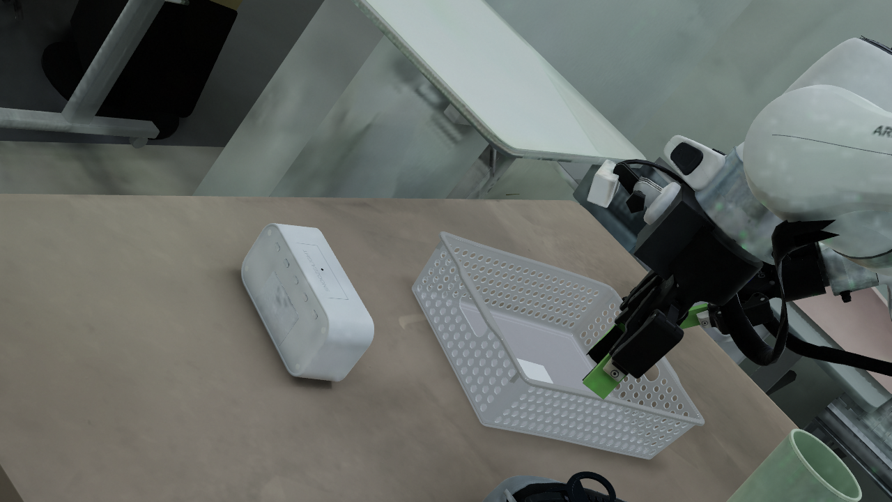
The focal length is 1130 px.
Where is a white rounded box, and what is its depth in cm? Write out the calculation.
Position in the image: (320, 309)
Opposite edges: (267, 225), (345, 375)
Apparent size = √((345 − 267)² + (375 − 225)²) = 169 px
Real size ≈ 14.8 cm
Distance = focal length × real size ÷ apparent size = 1130 × 14.8 ÷ 169 = 99.0 cm
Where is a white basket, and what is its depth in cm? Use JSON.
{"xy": [513, 381], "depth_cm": 103.7}
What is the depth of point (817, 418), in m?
2.398
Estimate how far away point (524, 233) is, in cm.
152.5
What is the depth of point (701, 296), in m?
0.896
